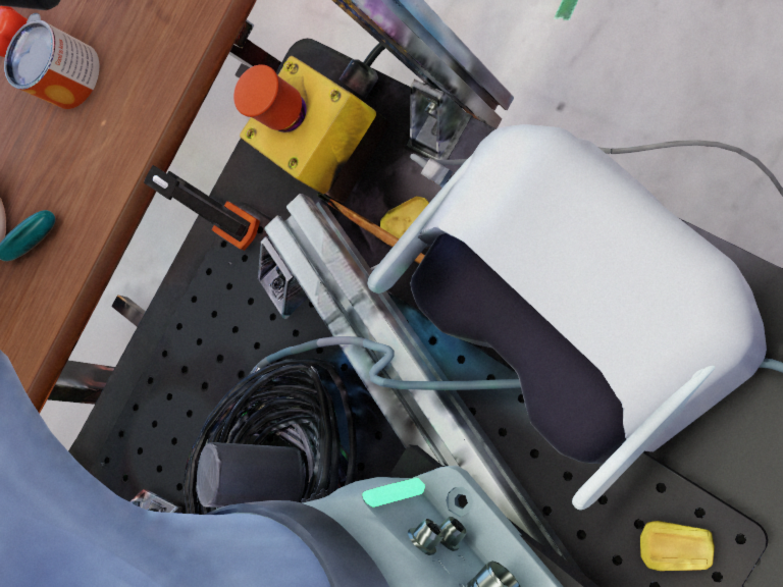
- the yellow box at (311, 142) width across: 72 millimeters
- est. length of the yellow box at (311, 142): 115 millimeters
